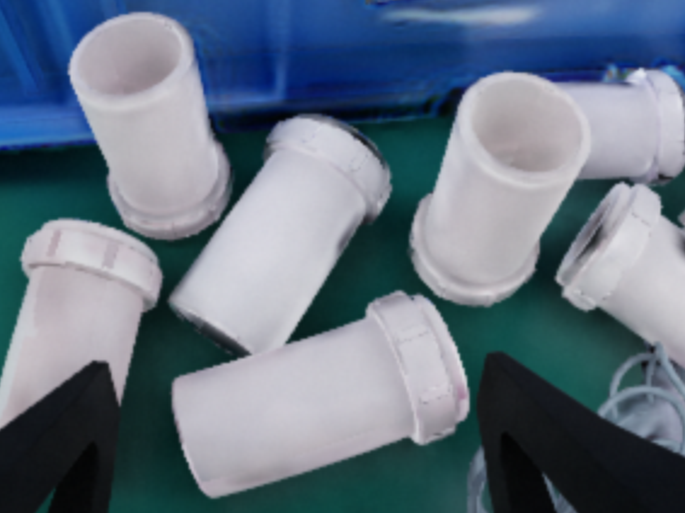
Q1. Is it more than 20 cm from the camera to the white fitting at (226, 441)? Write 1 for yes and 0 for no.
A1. 0

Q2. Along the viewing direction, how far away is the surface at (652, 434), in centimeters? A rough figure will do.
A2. approximately 13 cm

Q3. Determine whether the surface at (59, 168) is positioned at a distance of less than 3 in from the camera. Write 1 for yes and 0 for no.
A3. 0

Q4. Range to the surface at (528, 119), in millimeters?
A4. approximately 118 mm

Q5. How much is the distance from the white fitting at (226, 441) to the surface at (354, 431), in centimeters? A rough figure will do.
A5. approximately 2 cm

